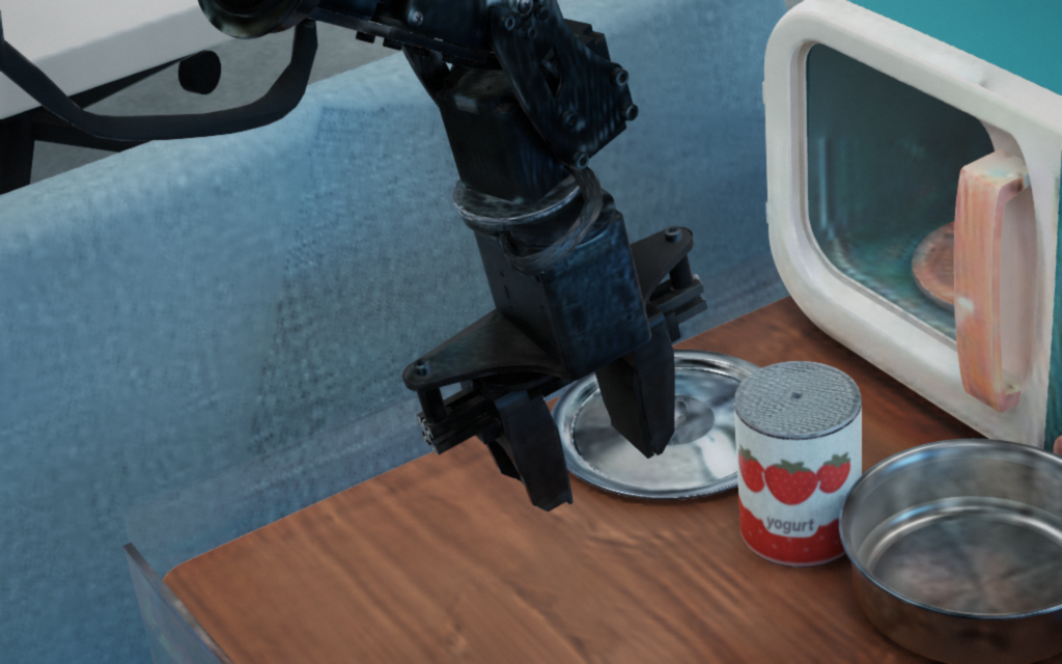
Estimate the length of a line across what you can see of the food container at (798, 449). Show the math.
True size ~ 7.5 cm
Opposite edges: (798, 361), (798, 567)
Size in pixels = 567 - 361 = 206 px
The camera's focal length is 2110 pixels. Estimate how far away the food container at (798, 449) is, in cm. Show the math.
Depth = focal length * true size / size in pixels = 2110 * 7.5 / 206 = 76.8 cm
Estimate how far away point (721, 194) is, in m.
1.03
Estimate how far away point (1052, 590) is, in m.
0.74
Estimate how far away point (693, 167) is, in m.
1.02
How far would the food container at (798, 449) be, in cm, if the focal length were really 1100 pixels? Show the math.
Depth = focal length * true size / size in pixels = 1100 * 7.5 / 206 = 40.0 cm
